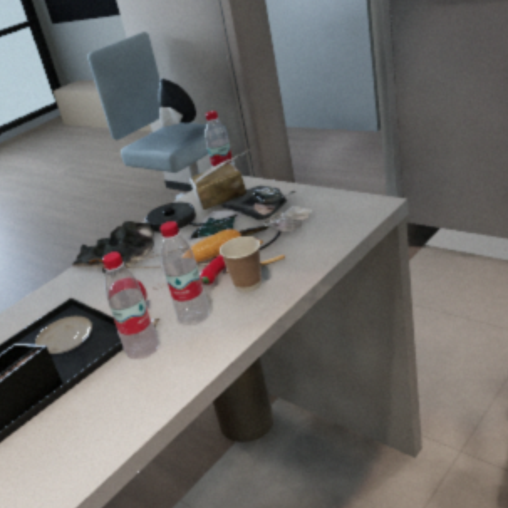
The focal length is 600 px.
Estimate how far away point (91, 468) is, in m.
0.89
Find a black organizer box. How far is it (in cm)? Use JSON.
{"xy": [29, 393], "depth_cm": 101.9}
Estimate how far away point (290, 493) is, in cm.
173.1
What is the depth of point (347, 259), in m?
1.24
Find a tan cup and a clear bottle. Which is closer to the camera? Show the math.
Tan cup: at (242, 252), depth ~ 122.2 cm
Clear bottle: at (180, 269), depth ~ 108.0 cm
Comparison: 108.0 < 122.2
Closer to the camera: clear bottle
